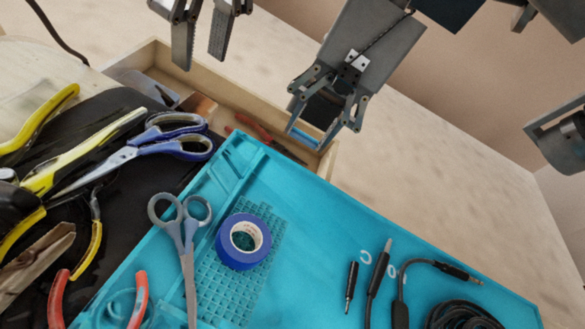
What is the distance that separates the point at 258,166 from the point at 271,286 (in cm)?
14.9

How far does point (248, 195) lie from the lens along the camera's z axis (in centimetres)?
35.1

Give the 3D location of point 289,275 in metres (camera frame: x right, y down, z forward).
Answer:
(-0.003, 0.116, 0.313)

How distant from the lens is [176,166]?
0.338 meters

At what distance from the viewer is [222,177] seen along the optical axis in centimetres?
35.1

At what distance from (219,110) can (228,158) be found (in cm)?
20.6

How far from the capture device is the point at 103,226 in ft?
0.883

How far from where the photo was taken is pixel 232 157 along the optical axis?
0.376 m

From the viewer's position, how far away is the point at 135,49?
18.42 inches

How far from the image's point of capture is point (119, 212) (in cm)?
28.2

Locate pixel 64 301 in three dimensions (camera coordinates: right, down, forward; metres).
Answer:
(-0.172, 0.103, 0.226)

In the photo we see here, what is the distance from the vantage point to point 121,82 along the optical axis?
0.436 meters

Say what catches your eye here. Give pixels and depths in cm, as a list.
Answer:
- brown clamp [49,245]: 22.7 cm
- large blue scissors [100,170]: 28.2 cm
- blue tape roll [242,220]: 30.4 cm
- yellow handled pliers [94,188]: 27.2 cm
- black audio cable [449,315]: 33.9 cm
- red handled side cutters [60,281]: 21.5 cm

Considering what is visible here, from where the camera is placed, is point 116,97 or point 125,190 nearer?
point 125,190

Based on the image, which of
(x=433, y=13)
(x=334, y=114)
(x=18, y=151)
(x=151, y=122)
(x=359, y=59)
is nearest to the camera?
(x=18, y=151)

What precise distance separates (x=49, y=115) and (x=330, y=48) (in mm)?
313

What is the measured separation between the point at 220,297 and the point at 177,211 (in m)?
0.095
